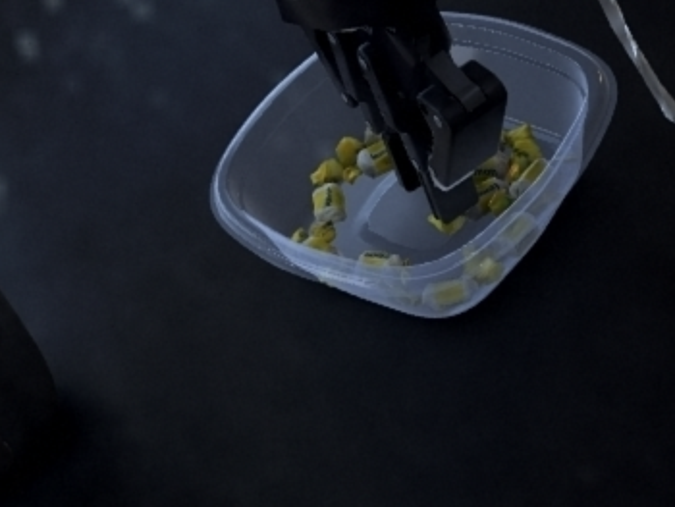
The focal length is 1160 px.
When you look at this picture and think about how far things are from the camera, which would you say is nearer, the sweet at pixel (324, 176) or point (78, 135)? sweet at pixel (324, 176)
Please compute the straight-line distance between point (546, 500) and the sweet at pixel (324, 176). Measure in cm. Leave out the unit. 22.0
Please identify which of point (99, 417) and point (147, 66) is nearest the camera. point (99, 417)
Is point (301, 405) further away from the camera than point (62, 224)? No.
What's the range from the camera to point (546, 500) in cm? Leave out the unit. 46.8
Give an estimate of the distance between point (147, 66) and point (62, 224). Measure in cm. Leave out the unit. 14.3
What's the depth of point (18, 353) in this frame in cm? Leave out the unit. 52.9
